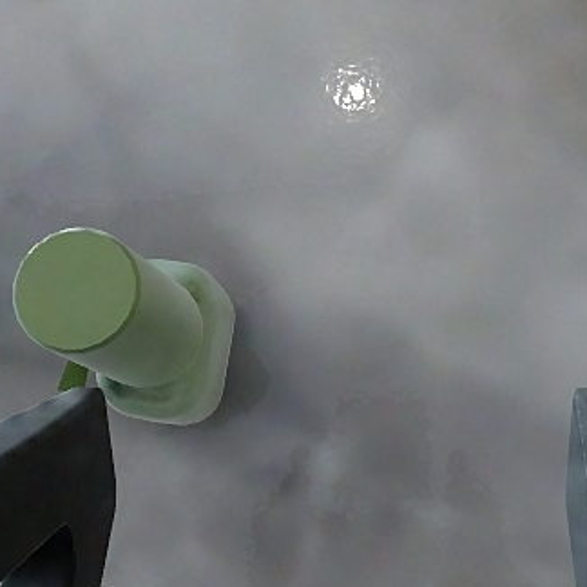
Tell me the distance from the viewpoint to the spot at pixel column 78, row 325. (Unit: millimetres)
157 millimetres
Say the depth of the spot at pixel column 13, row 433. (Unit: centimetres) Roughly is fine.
9 centimetres
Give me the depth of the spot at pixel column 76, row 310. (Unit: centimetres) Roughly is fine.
16 centimetres
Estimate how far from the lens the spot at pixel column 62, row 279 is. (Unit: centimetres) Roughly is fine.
16 centimetres
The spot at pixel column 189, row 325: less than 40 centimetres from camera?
Yes
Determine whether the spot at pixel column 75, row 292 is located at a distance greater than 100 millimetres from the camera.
Yes
